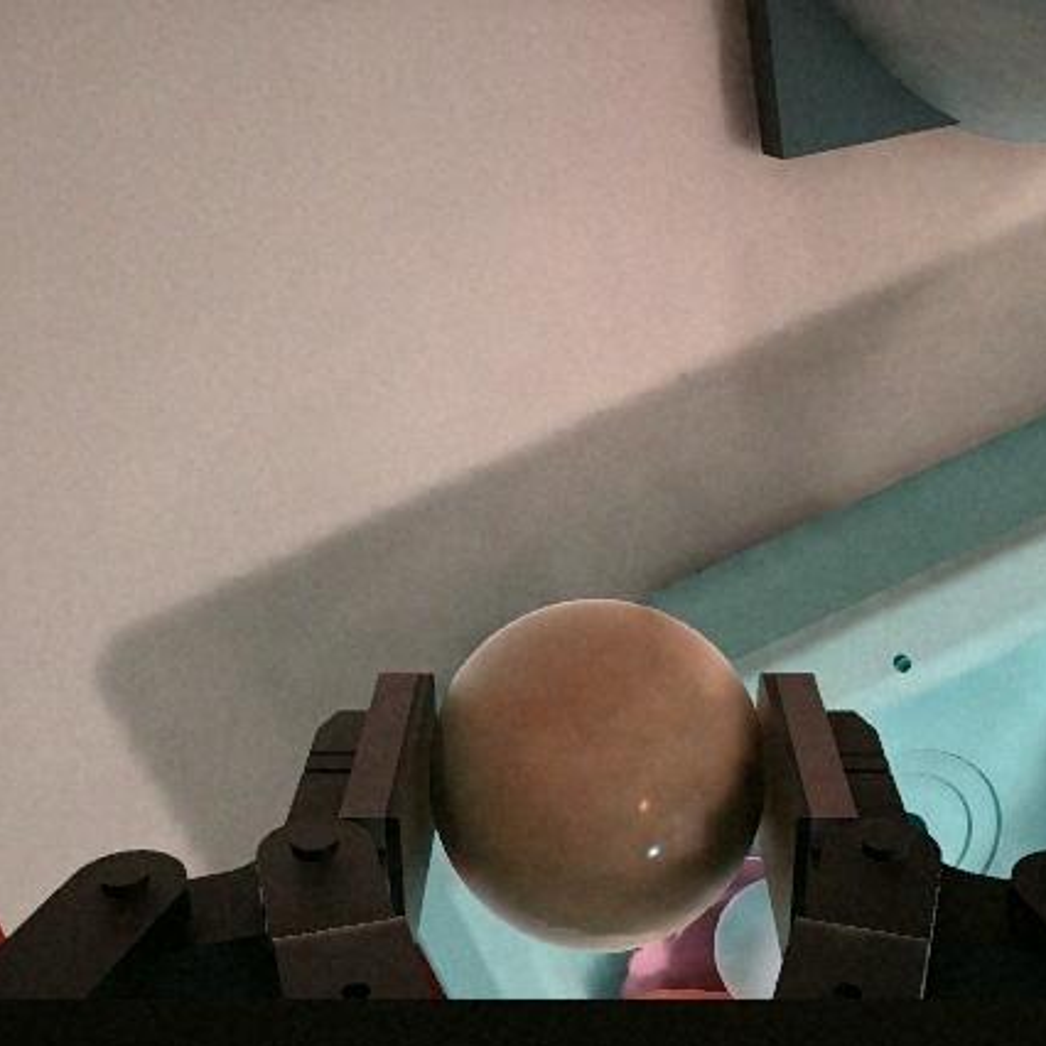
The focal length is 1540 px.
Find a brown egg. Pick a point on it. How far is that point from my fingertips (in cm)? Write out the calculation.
Where the fingertips would meet: pixel (596, 754), depth ≈ 20.0 cm
Brown egg: pixel (627, 818), depth ≈ 17.3 cm
Ahead = object depth - fingertip depth = 17.3 - 20.0 = -2.7 cm
Right of the fingertips ≈ 0.3 cm
Down from the fingertips ≈ 0.4 cm
Total distance = √(ahead² + right² + down²) = √((-2.7)² + 0.3² + 0.4²) = 2.7 cm
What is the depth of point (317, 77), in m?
0.38
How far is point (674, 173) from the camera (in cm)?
40.8
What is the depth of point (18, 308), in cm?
38.1
